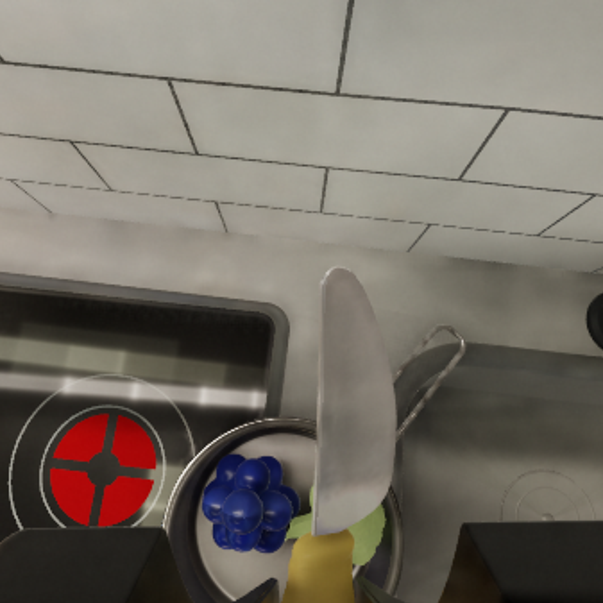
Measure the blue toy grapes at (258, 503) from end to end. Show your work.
Actual size: about 4.4 cm
Edges: (202, 503), (300, 503)
Size in the image = 300 - 202 = 98 px
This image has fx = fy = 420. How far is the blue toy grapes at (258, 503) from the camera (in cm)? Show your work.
Depth = focal length * actual size / size in the image = 420 * 4.4 / 98 = 18.9 cm
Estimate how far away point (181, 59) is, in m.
0.115
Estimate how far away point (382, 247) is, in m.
0.225
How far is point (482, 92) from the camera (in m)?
0.113
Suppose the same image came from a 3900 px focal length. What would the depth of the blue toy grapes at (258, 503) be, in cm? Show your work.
Depth = focal length * actual size / size in the image = 3900 * 4.4 / 98 = 175.1 cm
